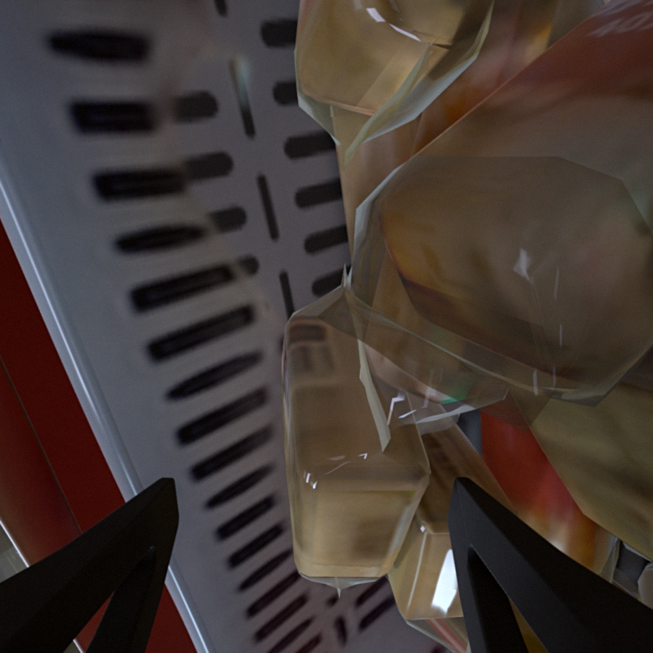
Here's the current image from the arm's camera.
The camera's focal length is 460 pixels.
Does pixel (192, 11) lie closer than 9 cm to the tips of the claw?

no

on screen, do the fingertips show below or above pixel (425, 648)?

above

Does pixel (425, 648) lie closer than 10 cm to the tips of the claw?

no

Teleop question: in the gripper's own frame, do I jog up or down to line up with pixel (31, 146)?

up

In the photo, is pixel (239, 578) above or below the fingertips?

below

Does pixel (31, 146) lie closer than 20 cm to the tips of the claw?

yes

